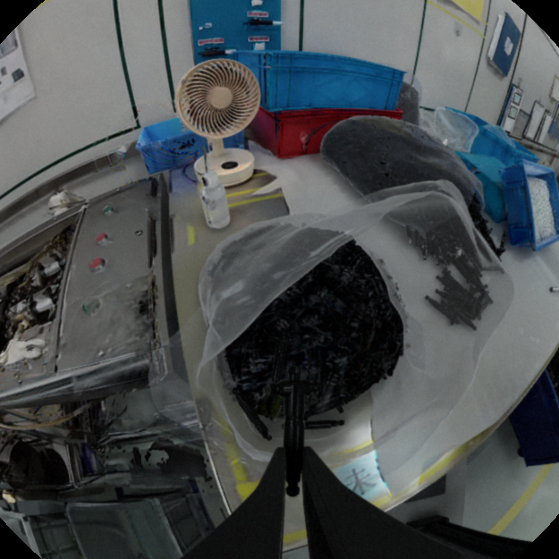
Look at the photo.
[request] What's the camera's distance to the blue basket at column 515, row 219?
A) 32.3 centimetres
B) 18.3 centimetres
[reply] A)
[request] What's the camera's distance to the translucent squeeze bottle at column 219, row 201?
A) 32.0 centimetres
B) 68.2 centimetres
C) 15.0 centimetres
[reply] A)
[request] What's the camera's distance to the surface at column 328, row 126?
A) 73.7 centimetres
B) 45.5 centimetres
[reply] B)
[request] What's the camera's distance to the loose black connector at column 293, row 415?
A) 4.8 centimetres
B) 2.7 centimetres
C) 8.5 centimetres
D) 1.6 centimetres
[reply] C)
[request] What's the camera's distance to the surface at column 238, row 356?
A) 10.2 centimetres
B) 7.0 centimetres
C) 14.9 centimetres
D) 21.6 centimetres
[reply] D)
